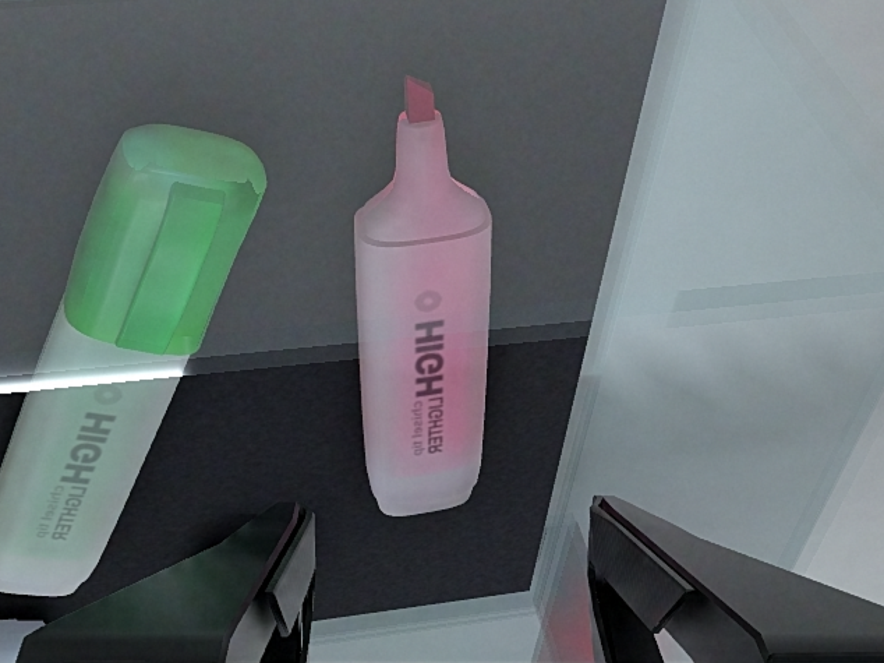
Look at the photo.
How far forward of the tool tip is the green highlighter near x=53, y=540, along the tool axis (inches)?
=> 1.7 inches
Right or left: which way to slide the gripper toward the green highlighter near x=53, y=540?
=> left
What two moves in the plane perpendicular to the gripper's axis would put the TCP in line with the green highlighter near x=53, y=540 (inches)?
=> left 3.0 inches, then down 1.0 inches
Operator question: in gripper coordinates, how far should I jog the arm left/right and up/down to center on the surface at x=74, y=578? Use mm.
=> left 75 millimetres, then down 40 millimetres
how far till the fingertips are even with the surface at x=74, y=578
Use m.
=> 0.050 metres
